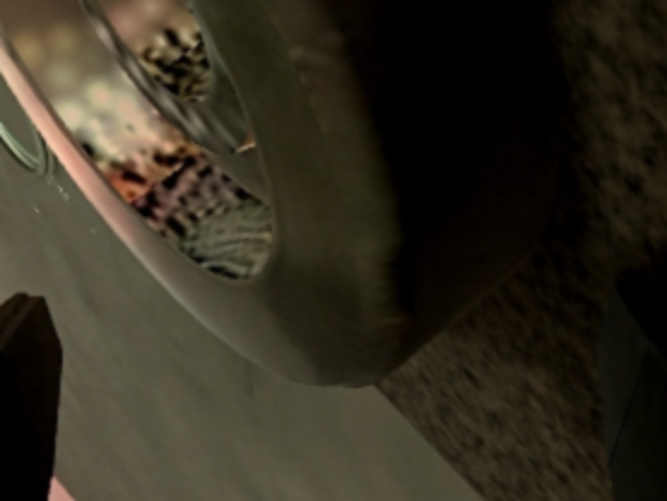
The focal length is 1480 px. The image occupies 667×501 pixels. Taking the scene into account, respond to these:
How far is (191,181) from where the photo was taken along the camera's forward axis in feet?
0.642

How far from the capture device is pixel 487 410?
0.201m

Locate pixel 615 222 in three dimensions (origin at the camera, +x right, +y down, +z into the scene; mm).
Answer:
(28, -3, 146)

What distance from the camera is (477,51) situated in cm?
13.3

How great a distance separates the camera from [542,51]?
13.8 cm

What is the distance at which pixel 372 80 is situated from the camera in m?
0.127

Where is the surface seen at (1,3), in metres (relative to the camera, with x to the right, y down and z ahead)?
(-0.044, -0.032, 0.196)

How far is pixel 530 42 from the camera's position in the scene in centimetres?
13.6

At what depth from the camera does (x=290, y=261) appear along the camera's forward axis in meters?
0.155

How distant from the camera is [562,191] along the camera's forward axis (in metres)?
0.151

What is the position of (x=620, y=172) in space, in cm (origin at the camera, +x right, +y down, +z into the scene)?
(2.7, -0.7, 14.0)

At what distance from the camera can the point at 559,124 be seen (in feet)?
0.474
